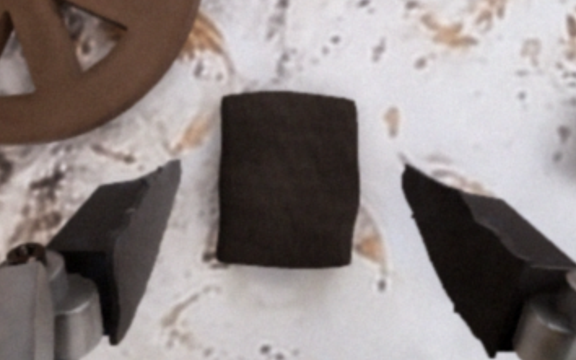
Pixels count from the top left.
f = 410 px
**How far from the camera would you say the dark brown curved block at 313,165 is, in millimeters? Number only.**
131

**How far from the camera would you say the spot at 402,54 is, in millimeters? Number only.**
142

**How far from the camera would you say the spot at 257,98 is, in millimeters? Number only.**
134

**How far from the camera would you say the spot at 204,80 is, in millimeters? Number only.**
139

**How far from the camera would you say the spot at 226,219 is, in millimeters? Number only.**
132

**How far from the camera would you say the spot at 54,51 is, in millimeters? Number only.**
129

